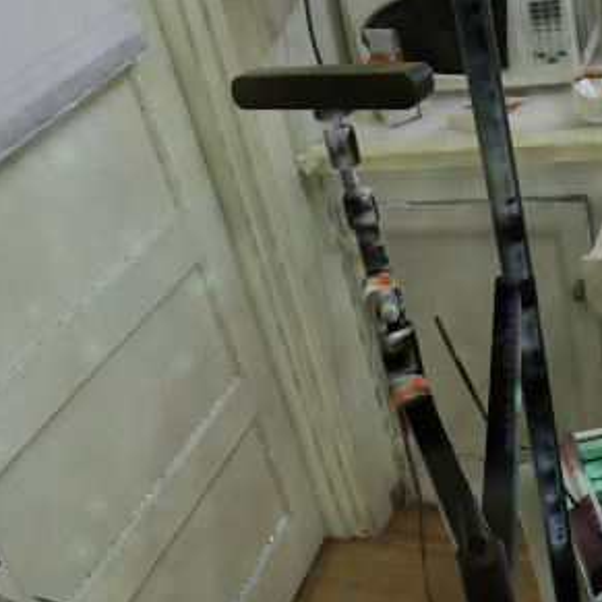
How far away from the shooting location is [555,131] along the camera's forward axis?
1.697 metres

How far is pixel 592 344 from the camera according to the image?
1.855 m

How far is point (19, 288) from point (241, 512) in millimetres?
744

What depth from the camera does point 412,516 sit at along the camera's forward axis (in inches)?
90.04

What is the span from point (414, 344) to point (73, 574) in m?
1.099

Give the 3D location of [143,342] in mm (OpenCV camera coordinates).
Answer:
(-265, 71, 1714)

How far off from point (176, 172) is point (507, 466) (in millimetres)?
1279

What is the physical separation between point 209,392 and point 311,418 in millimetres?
332

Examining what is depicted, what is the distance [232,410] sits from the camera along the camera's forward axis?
6.371 ft

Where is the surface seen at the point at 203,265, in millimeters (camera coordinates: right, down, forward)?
(-177, -65, 1860)

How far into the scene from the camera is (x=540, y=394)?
0.794 m

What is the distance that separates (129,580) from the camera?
1.664m

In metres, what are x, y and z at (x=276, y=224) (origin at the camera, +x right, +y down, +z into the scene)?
(-0.045, -0.145, 1.892)

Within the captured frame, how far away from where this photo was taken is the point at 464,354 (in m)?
2.018

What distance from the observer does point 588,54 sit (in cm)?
191.4

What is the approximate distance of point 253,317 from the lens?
6.592 feet
